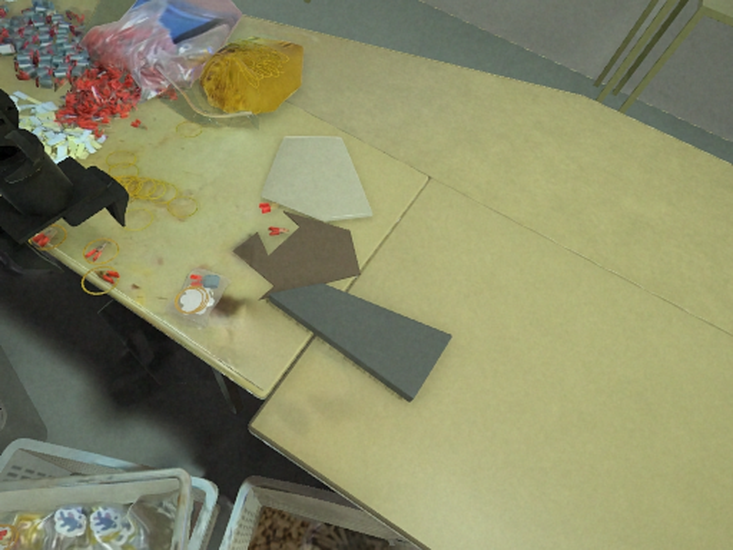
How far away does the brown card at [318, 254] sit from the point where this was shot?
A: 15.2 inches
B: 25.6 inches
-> B
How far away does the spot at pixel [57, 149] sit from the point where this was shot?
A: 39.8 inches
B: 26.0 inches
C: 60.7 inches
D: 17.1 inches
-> B
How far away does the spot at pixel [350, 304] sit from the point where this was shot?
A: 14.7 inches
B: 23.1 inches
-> B
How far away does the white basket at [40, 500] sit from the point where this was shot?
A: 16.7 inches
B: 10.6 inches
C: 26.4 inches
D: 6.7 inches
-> C
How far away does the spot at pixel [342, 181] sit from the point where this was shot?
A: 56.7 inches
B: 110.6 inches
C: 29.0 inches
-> C
